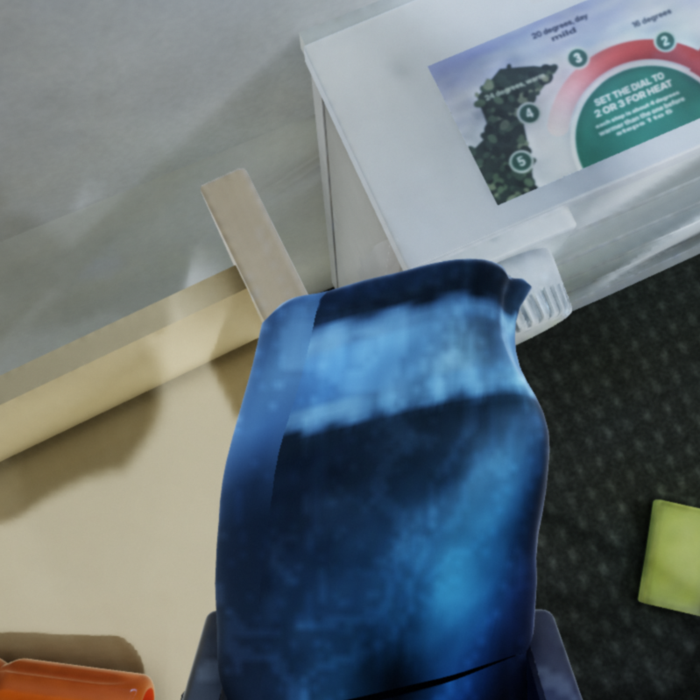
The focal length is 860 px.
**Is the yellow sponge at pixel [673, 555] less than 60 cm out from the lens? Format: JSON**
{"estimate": false}

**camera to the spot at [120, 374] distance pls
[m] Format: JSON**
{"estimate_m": 0.384}

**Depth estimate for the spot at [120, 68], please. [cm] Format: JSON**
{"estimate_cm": 38.2}

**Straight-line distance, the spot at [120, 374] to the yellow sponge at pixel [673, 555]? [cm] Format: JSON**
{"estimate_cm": 75.4}

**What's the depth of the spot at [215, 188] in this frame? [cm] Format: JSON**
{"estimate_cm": 33.2}

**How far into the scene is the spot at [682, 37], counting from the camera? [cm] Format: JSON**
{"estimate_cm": 41.2}

